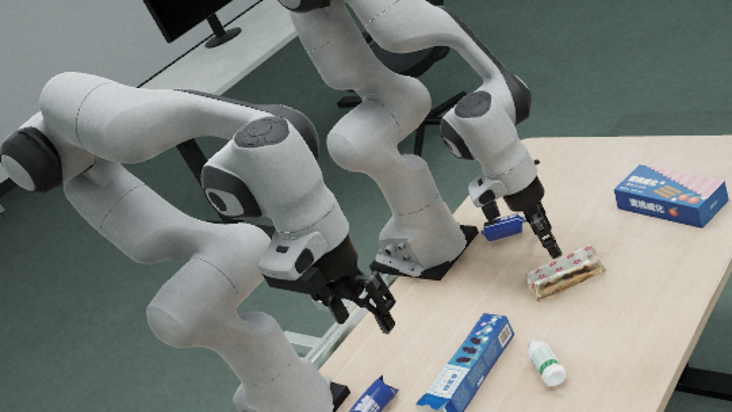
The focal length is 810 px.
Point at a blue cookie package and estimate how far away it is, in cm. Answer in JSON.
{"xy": [449, 407], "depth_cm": 138.3}
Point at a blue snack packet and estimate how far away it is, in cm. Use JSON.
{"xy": [367, 408], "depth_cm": 145.3}
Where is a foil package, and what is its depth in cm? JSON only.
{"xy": [554, 278], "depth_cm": 155.5}
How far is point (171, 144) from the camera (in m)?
1.184
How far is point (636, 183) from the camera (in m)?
1.682
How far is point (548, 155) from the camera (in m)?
2.010
